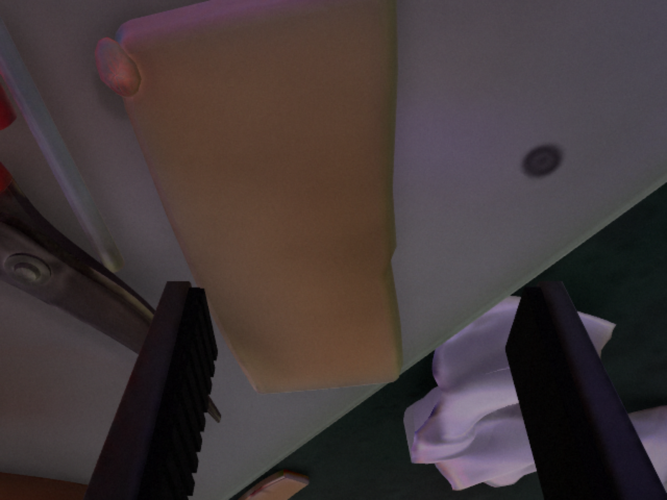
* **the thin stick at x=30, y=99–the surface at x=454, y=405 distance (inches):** 7.7
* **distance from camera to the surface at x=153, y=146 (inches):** 4.9
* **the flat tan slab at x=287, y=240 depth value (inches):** 5.6
